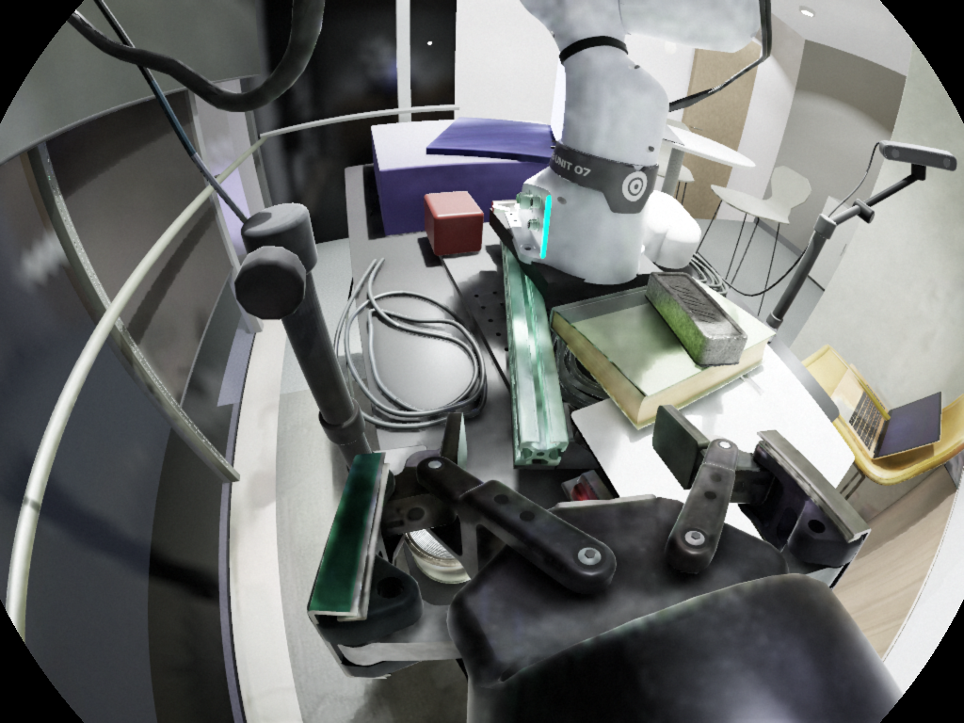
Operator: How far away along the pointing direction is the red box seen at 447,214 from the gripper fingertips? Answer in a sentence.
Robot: The forward offset of the red box seen at 447,214 from the gripper's fingertips along the tool axis is 37 cm.
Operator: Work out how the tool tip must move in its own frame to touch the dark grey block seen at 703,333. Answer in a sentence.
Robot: Relative to the gripper's fingertips, the dark grey block seen at 703,333 is positioned 14 cm to the right, 2 cm up and 11 cm forward.
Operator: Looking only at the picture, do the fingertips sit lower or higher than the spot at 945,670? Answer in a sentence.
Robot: The fingertips are higher in the picture.
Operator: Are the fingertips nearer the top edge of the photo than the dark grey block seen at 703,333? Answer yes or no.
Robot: No.
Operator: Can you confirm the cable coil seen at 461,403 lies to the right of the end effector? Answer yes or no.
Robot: no
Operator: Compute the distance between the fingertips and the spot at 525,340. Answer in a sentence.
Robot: From the end effector fingertips to the spot at 525,340 it is 19 cm.
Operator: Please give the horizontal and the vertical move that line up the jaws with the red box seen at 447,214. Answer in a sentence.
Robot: To line the gripper up with the red box seen at 447,214, it should move 9 cm to the left and 12 cm up.
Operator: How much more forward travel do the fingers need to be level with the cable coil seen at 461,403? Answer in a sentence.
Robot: The cable coil seen at 461,403 lies ahead of the gripper tips, along the gripper axis, by 17 cm.
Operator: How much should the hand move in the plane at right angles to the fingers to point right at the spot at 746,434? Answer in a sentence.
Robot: The gripper is lined up with the spot at 746,434 once it moves 21 cm to the right and 7 cm down.
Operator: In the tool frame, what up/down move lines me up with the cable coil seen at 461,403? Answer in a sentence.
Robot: For the arm to point straight at the cable coil seen at 461,403, its up/down shift in gripper coordinates is 7 cm down.
